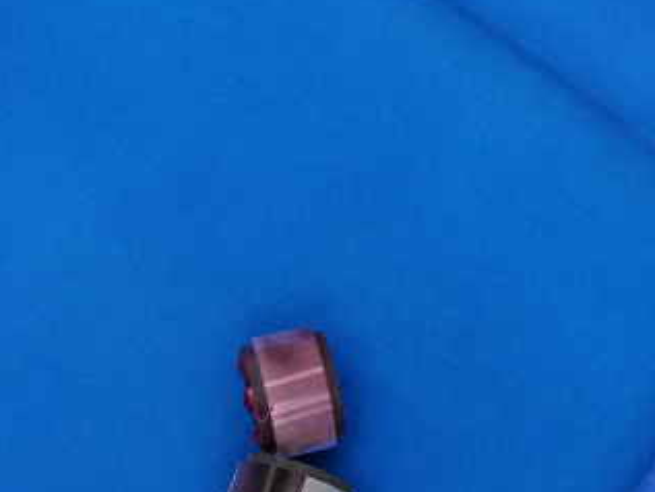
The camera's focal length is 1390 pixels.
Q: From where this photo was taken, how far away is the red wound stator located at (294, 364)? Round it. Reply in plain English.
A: 0.39m, roughly.
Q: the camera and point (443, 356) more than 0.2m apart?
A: yes
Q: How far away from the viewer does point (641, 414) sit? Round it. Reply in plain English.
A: Approximately 0.42m.
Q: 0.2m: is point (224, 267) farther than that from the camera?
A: yes
